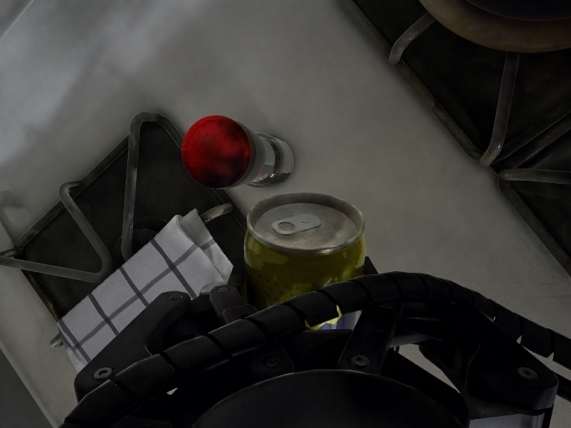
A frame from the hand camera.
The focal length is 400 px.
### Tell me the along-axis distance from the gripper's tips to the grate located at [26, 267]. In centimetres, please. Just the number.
12.9

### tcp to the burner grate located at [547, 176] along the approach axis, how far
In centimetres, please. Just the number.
5.5

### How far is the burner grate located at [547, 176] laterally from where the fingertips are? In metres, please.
right: 0.160

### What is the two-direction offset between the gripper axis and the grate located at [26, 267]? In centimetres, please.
left: 24.0, down: 5.7

